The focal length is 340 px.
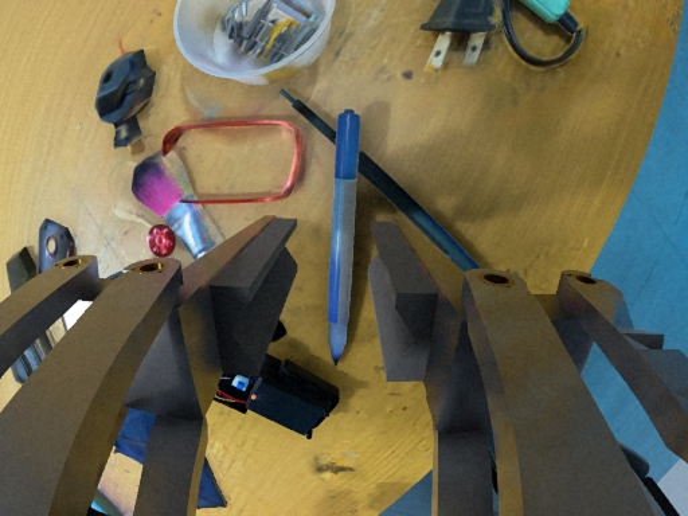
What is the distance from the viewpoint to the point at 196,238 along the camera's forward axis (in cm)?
15.1

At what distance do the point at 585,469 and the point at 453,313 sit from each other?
0.03 meters

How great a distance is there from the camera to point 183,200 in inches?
5.82

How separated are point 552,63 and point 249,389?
0.759ft

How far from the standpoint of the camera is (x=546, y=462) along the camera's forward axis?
0.02m

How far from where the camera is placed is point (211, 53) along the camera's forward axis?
13.0 centimetres

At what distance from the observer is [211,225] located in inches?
6.14

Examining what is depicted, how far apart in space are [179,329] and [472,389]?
0.149 ft

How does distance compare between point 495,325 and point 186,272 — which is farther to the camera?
point 186,272

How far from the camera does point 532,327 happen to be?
3.2 cm

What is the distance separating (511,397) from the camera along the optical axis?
0.073 ft

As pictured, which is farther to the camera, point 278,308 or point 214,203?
point 214,203

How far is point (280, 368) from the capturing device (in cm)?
16.5

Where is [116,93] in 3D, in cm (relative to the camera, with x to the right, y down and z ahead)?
(-11.0, -7.9, 12.2)

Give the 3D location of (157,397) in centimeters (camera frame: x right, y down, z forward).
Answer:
(-3.2, 2.4, 4.8)

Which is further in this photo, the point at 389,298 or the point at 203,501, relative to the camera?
the point at 203,501

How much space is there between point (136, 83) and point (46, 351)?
20.5 cm
